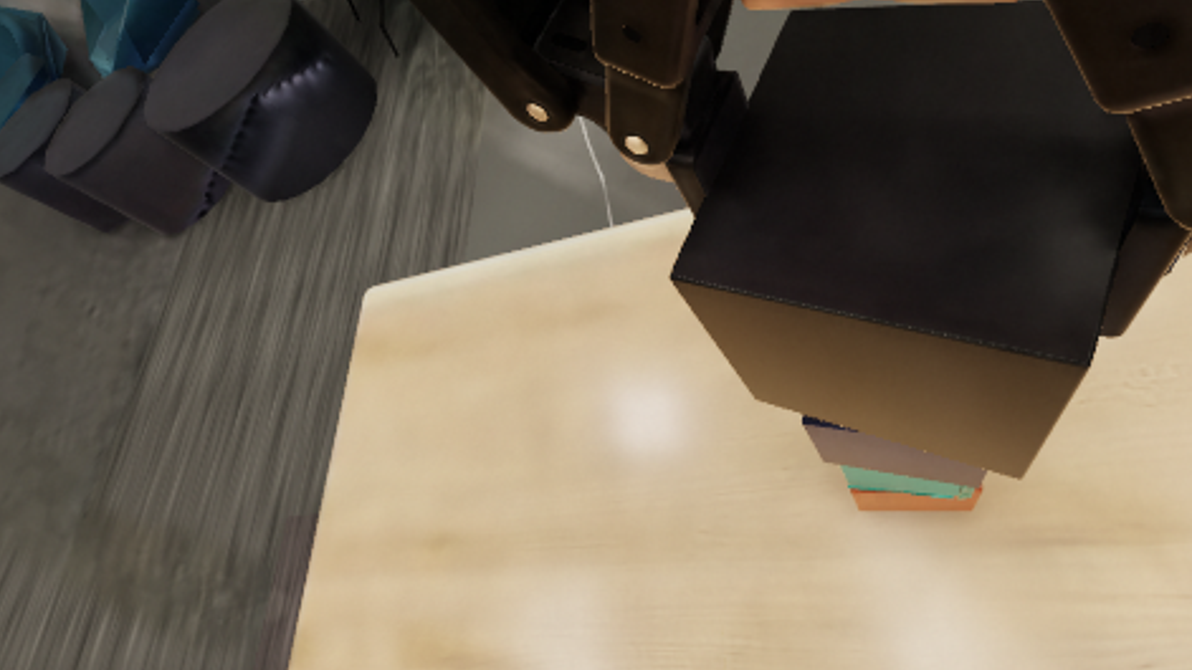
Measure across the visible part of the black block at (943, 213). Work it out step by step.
True size: about 6.5 cm
Edge pixels: (729, 148), (1118, 266)
Apparent size = sqrt((1118 - 729)^2 + (266 - 148)^2) = 407 px
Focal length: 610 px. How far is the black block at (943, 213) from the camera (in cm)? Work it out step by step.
Distance from the camera = focal length * true size / apparent size = 610 * 6.5 / 407 = 9.7 cm
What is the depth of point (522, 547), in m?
0.355
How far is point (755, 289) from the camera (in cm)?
10.3
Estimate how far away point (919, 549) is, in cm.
28.0
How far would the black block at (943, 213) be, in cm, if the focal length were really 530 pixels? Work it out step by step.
Distance from the camera = focal length * true size / apparent size = 530 * 6.5 / 407 = 8.5 cm
